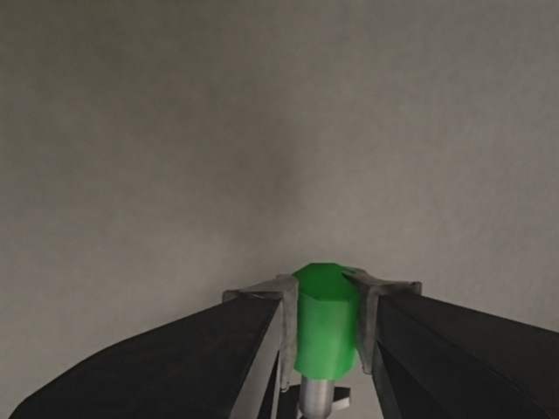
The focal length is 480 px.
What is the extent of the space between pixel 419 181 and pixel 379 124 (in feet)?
0.075

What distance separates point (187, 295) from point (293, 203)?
3.7 cm

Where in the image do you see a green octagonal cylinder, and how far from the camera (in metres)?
(315, 332), 0.100 metres

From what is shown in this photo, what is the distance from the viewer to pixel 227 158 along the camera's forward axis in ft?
0.384

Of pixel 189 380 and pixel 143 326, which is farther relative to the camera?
pixel 143 326

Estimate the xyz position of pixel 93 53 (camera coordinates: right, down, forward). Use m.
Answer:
(-0.038, -0.032, 0.099)

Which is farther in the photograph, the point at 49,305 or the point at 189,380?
the point at 49,305

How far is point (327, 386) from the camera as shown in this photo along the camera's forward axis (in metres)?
0.111

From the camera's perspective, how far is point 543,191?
0.156m

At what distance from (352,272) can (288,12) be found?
2.35 inches

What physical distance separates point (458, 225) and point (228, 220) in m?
0.073

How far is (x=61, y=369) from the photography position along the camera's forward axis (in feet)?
0.406

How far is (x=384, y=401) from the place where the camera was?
0.303 feet

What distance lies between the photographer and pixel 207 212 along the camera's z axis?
121 millimetres

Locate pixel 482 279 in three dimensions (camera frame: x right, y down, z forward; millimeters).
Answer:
(68, 24, 162)

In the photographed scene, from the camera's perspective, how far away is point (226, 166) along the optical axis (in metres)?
0.118

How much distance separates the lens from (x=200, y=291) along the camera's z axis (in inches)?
5.06
